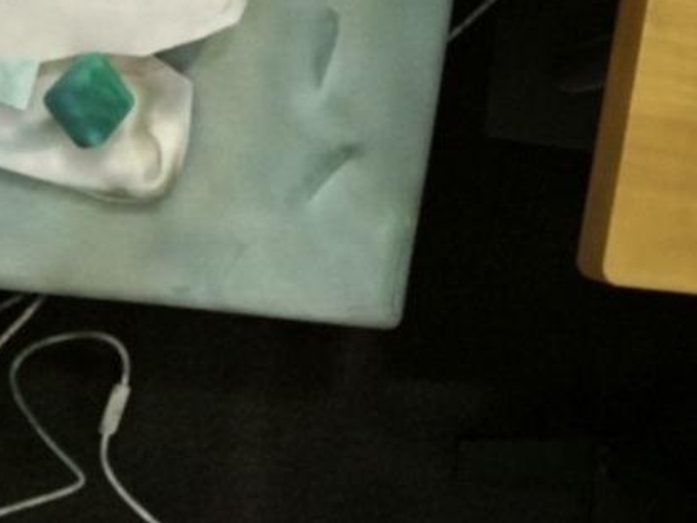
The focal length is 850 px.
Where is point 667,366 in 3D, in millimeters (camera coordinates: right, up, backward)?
(534, -177, -1461)

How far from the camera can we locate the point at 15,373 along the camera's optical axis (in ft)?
3.870

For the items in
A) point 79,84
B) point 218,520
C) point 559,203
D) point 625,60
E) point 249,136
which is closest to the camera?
point 625,60

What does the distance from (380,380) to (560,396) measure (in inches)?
12.23

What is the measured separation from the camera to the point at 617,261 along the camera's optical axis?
58.1cm

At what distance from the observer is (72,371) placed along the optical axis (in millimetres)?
1221

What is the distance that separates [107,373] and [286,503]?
0.345 m

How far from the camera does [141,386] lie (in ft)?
4.092

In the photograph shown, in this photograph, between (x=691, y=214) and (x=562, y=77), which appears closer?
(x=691, y=214)

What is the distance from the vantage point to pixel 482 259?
53.63 inches

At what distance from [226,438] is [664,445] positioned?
689mm

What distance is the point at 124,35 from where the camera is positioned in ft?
2.281

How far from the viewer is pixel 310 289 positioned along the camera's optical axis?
0.842m

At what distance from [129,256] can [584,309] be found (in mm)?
864

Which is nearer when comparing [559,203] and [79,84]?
[79,84]

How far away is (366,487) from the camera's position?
4.426 feet

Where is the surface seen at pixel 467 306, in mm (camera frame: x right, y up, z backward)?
(187, -72, -1363)
